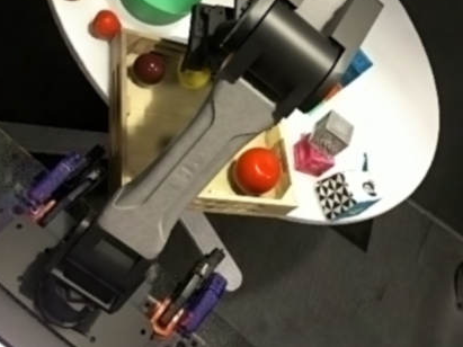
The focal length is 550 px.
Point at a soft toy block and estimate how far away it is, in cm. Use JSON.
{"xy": [344, 194], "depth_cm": 96.4}
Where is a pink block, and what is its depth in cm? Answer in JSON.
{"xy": [320, 163], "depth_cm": 100.7}
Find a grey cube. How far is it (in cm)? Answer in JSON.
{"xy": [330, 128], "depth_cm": 97.0}
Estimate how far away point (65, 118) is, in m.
1.630
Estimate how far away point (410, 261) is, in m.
2.158
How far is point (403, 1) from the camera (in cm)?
170.7
